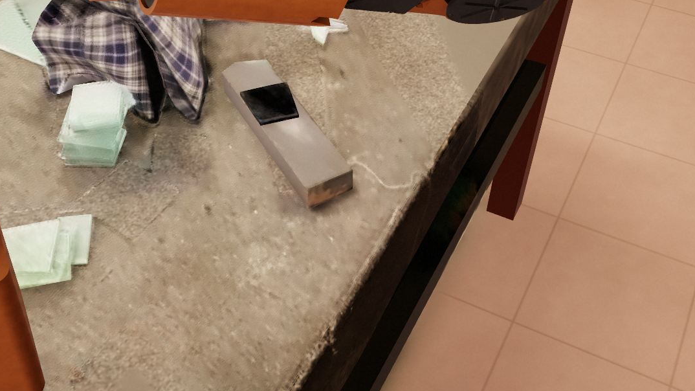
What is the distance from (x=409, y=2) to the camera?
418 millimetres

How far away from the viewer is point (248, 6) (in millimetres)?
362

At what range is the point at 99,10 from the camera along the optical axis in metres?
0.807

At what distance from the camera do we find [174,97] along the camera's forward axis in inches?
31.61

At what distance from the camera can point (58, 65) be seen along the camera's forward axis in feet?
2.726

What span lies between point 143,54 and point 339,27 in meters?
0.229

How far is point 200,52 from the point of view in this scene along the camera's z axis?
848 millimetres

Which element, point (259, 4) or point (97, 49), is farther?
point (97, 49)

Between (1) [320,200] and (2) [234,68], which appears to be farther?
(2) [234,68]

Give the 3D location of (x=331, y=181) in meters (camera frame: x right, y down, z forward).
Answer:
(-0.014, -0.013, 0.721)

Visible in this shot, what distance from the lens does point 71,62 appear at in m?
0.822

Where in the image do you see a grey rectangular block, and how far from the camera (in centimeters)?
(292, 144), 74.9 centimeters

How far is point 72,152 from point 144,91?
94 millimetres

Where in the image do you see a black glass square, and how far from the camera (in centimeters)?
[272,99], 78.3 centimeters

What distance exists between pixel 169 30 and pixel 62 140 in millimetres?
148

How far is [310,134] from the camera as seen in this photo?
75.8 centimetres

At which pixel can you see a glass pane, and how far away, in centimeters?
(61, 270), 66.8 centimeters

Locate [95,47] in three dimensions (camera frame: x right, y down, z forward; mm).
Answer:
(-250, -147, 786)

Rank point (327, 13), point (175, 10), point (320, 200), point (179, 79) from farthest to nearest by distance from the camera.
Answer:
point (179, 79) → point (320, 200) → point (327, 13) → point (175, 10)

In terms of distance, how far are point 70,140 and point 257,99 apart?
0.185 meters
